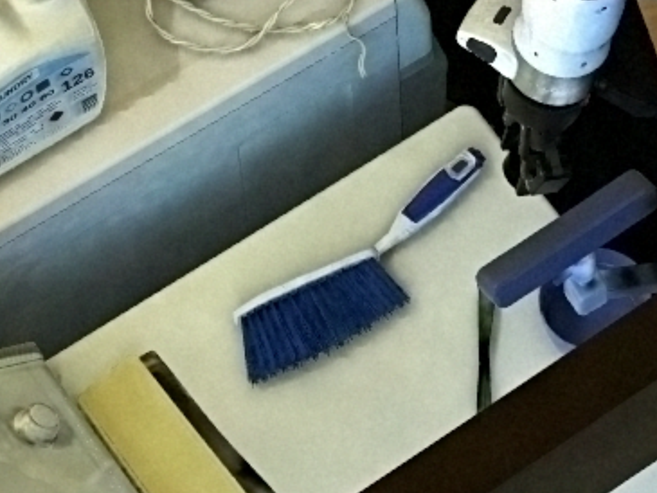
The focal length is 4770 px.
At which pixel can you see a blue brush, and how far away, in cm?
(294, 306), 455.7 cm

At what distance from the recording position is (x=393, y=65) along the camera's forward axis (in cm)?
475.8

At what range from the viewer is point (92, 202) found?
4616 mm

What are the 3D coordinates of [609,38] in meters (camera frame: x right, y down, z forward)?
(0.247, -0.183, 4.186)

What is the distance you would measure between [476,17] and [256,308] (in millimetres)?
449

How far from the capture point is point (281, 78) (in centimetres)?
463.1

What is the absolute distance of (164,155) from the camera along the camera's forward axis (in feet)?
15.17

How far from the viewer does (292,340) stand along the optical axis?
4542 millimetres

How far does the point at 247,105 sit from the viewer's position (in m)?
4.64

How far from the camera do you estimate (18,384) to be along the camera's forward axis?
14.688 ft

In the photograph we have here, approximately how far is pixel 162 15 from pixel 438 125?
28.9 cm

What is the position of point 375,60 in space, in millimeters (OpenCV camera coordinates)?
(46, -184, 4722)

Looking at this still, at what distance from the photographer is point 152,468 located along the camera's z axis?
14.826 ft

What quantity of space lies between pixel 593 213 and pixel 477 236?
0.50m

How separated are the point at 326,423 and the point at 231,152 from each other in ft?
1.07
